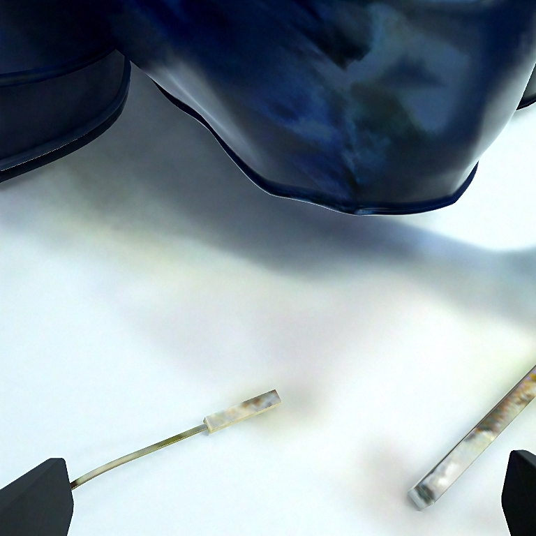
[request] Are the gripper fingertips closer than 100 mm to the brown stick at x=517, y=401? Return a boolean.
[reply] false
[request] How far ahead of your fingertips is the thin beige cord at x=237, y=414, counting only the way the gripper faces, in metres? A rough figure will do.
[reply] That'd be 0.17 m.
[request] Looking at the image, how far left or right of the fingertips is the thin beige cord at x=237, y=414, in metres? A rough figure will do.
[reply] About 0.02 m to the left.
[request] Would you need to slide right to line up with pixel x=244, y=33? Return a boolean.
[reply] false
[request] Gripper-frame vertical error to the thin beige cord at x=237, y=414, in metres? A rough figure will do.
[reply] The TCP, moving up or down in the gripper's own frame to center on the thin beige cord at x=237, y=414, needs to go 0.12 m down.
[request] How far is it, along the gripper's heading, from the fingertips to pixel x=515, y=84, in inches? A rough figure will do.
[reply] Estimated 10 in.
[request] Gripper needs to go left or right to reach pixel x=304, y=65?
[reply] It's right for pixel x=304, y=65.
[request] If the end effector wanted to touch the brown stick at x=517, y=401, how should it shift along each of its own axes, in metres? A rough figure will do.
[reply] You'd move 0.16 m to the right, 0.13 m down and 0.21 m forward.
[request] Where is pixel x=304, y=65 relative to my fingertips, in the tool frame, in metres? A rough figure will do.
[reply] The TCP reaches pixel x=304, y=65 after a tool-frame translation of 0.01 m to the right, 0.07 m up and 0.18 m forward.
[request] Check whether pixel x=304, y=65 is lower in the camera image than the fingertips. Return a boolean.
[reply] False.
